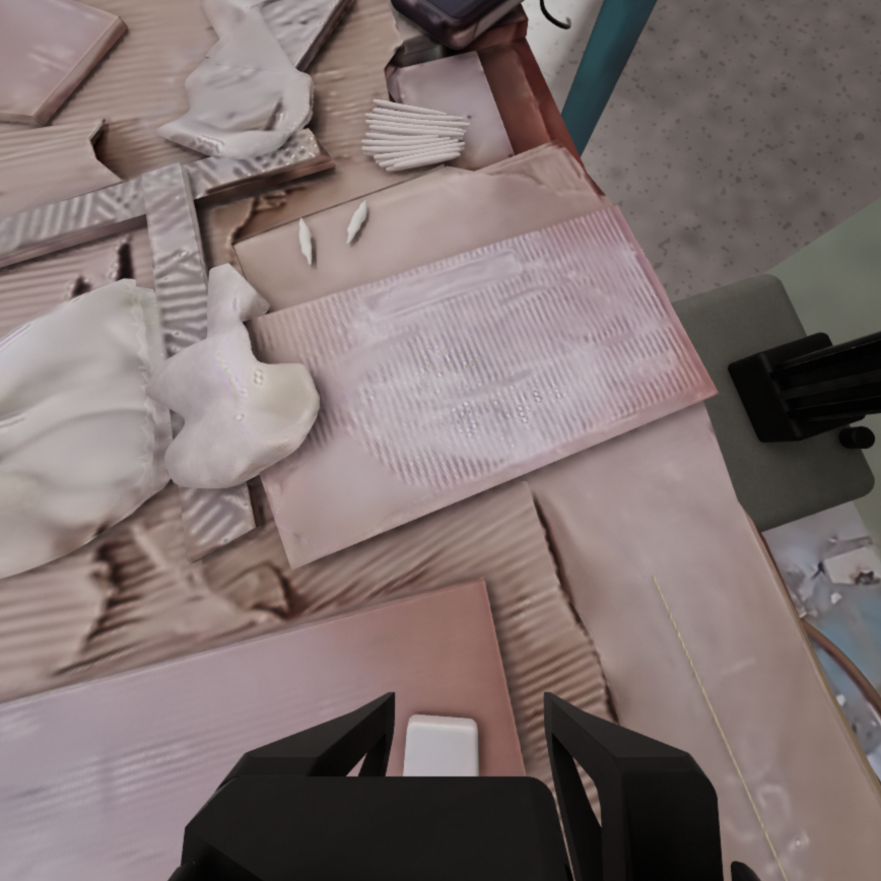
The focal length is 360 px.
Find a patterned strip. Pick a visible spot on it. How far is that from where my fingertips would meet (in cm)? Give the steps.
Where the fingertips would meet: pixel (469, 708), depth ≈ 14.6 cm
Patterned strip: pixel (12, 238), depth ≈ 26.5 cm
Forward = object depth - fingertip depth = 26.5 - 14.6 = 11.9 cm
Right of the fingertips ≈ -33.3 cm
Down from the fingertips ≈ -24.5 cm
Distance = √(forward² + right² + down²) = √(11.9² + (-33.3)² + (-24.5)²) = 43.0 cm
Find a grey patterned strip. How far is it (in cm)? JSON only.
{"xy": [161, 206], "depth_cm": 26.7}
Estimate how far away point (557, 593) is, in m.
0.234
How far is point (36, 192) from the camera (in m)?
0.283
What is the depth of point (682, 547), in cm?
24.5
